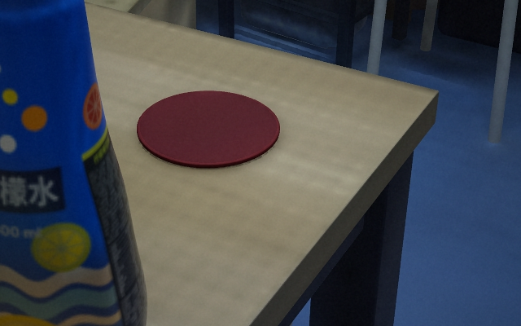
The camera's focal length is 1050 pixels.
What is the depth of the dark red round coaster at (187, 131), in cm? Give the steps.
True size ≈ 9.0 cm
Edges: (136, 129), (279, 129)
Size in the image = 279 − 136 = 143 px
Distance from the camera = focal length × true size / size in the image = 1050 × 9.0 / 143 = 66.1 cm
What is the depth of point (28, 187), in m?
0.400
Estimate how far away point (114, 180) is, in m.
0.428
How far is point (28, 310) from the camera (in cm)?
42.7
